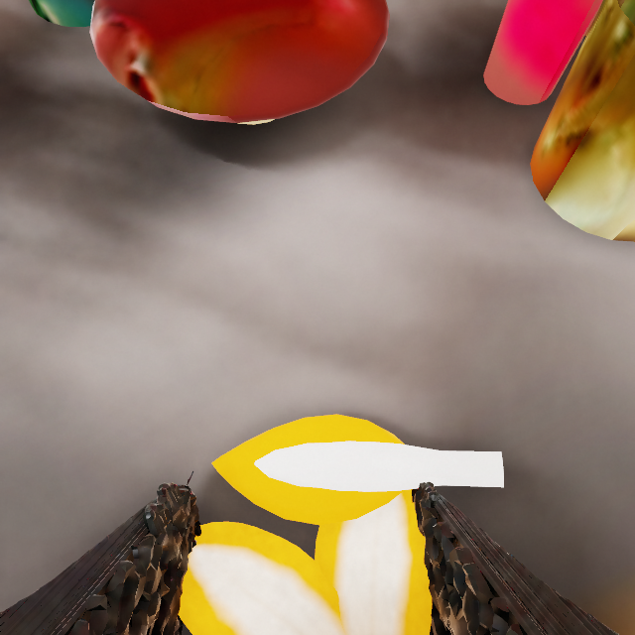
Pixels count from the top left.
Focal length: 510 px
- For this image, determine the depth of the loose petal at column 295, row 471. Tell me briefly.
- Close to 95 millimeters.
- How much distance separates the camera from the spot at pixel column 92, row 628? Tell me briefly.
- It's about 54 millimeters away.
- Can you see whether the spot at pixel column 363, row 435 or the spot at pixel column 553, row 22 is farther from the camera? Tell me briefly.
- The farther one is the spot at pixel column 553, row 22.
- Do you think the spot at pixel column 108, row 545 or the spot at pixel column 98, row 56 is closer to the camera? Tell me briefly.
- The spot at pixel column 108, row 545 is in front.
- The spot at pixel column 232, row 75 — depth? Tell me briefly.
- About 103 millimeters.
- How far is the spot at pixel column 360, row 568 from me, looking through this camera? Tell me briefly.
- Close to 87 millimeters.
- Next, the distance between the loose petal at column 295, row 471 and the spot at pixel column 108, row 545. Tell me briefly.
- It comes to 36 millimeters.
